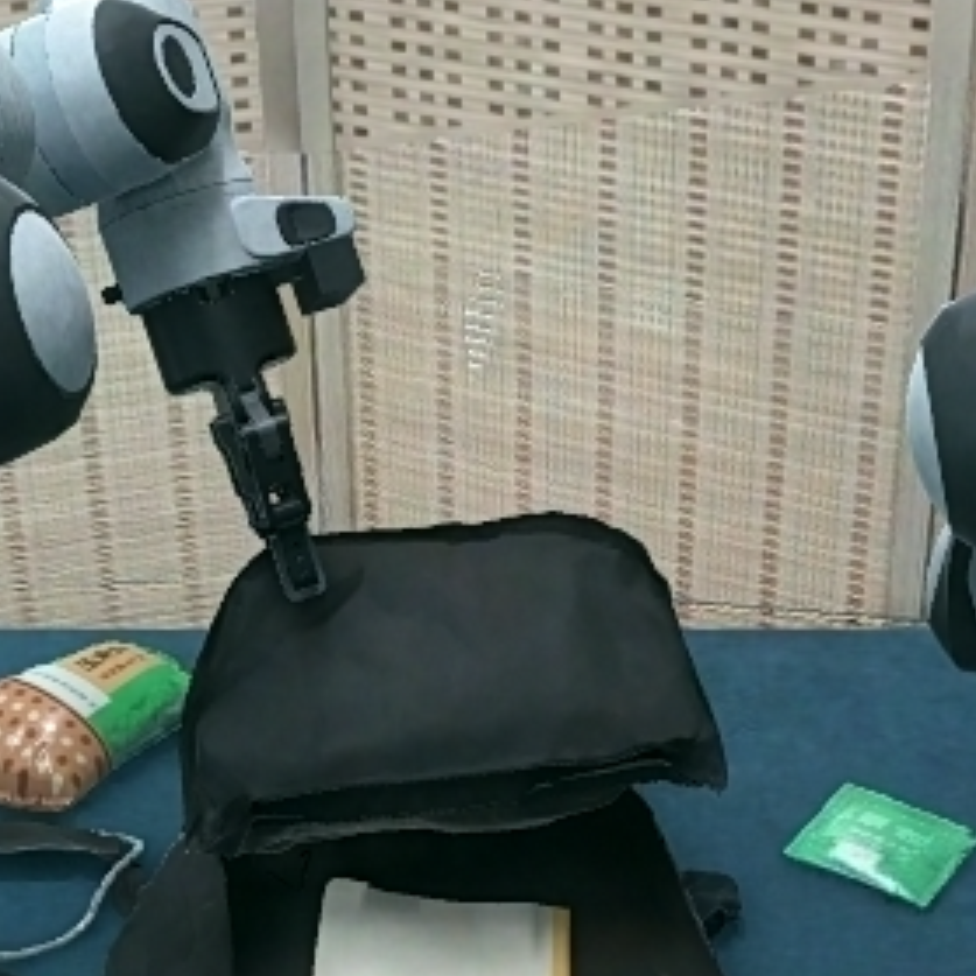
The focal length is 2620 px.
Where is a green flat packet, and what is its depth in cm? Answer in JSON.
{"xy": [932, 844], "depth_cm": 160.4}
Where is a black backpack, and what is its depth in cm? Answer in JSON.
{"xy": [481, 771], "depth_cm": 141.7}
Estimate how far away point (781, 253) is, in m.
1.741
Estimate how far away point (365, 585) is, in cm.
143.4
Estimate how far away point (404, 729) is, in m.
1.410
